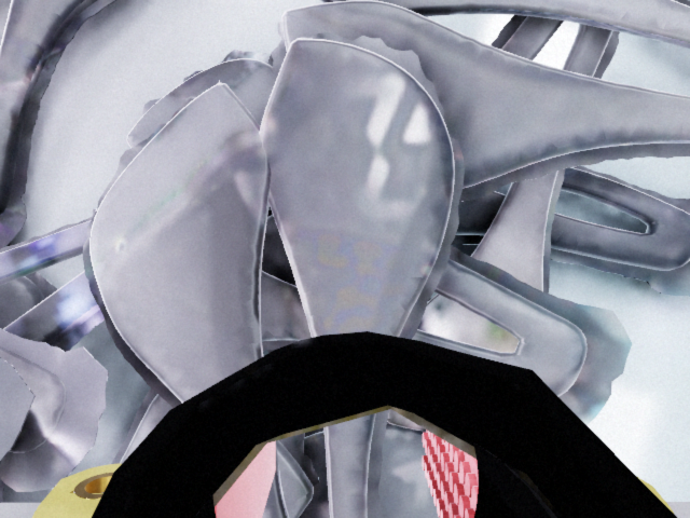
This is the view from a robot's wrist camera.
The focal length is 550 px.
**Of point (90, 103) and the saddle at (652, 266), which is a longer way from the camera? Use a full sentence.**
For point (90, 103) versus the saddle at (652, 266), the deeper object is point (90, 103).

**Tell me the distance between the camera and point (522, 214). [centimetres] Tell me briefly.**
Point (522, 214) appears at a camera distance of 24.3 centimeters.

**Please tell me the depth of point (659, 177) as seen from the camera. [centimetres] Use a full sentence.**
As far as I can tell, point (659, 177) is 28.9 centimeters from the camera.

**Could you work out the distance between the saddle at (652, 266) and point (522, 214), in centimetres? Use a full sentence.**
The direct distance between the saddle at (652, 266) and point (522, 214) works out to 7.3 centimeters.

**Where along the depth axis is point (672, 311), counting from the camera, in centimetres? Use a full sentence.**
In this image, the depth of point (672, 311) is roughly 27.5 centimeters.

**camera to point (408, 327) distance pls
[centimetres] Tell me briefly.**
Point (408, 327) lies at roughly 21.2 centimeters from the camera.

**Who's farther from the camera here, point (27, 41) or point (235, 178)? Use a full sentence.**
Of point (27, 41) and point (235, 178), the more distant from the viewpoint is point (27, 41).

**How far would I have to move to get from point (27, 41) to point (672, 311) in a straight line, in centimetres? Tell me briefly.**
Between point (27, 41) and point (672, 311), the distance is 34.8 centimeters.

